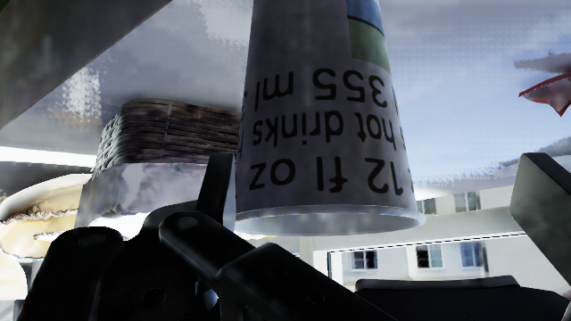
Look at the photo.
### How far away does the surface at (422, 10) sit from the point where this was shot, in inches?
10.8 inches.

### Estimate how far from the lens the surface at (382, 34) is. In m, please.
0.234 meters.

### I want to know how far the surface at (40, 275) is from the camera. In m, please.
0.093 meters.

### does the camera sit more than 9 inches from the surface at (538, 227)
No.

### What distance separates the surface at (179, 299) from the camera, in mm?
111 millimeters.

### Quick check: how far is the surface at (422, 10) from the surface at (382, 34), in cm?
5.5 centimeters.

